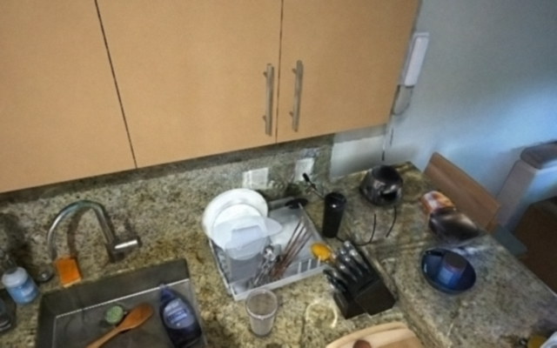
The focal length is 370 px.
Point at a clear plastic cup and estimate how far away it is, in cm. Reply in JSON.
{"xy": [265, 302], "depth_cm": 123.6}
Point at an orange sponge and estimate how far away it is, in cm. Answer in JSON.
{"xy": [73, 277], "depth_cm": 135.7}
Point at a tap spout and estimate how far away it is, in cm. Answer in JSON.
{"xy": [115, 258], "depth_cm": 143.7}
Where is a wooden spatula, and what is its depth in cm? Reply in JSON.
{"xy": [136, 318], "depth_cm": 142.9}
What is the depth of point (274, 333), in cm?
124.9
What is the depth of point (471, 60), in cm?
163.2
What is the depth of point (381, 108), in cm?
116.7
